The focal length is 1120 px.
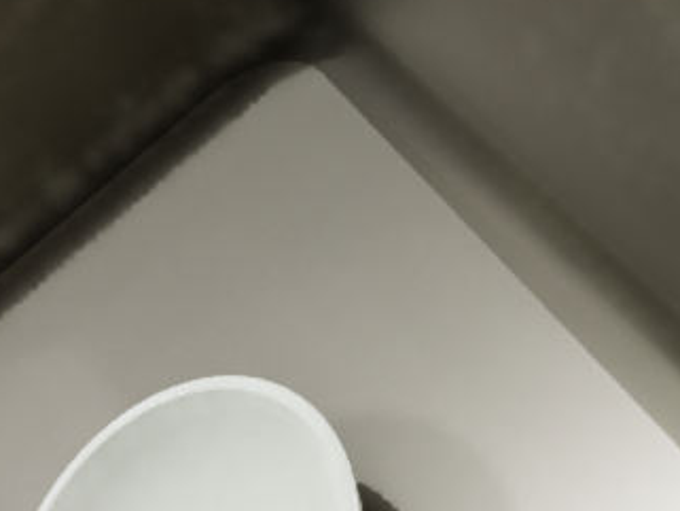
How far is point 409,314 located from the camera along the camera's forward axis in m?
0.341

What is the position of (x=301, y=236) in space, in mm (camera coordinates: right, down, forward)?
(-13, -6, 384)

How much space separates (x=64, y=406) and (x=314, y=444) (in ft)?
0.479

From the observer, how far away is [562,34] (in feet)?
0.646

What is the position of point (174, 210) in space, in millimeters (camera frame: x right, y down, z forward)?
(-63, -17, 427)

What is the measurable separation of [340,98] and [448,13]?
5.95 inches

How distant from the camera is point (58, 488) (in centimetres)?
31.1

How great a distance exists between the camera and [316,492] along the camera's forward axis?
29.4 cm

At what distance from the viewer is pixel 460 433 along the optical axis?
308 millimetres

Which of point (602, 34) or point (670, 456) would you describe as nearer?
point (602, 34)

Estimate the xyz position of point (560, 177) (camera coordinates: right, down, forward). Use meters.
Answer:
(0.056, -0.020, 0.287)

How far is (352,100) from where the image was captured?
1.348 ft

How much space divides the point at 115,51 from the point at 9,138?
2.20 inches

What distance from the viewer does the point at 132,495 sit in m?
0.318

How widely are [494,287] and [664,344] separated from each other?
0.058 m

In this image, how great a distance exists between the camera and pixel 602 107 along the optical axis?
20.7 cm

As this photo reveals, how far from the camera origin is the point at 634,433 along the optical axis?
0.929 feet

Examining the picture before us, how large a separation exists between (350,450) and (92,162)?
204mm

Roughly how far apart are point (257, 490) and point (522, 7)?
0.163 metres
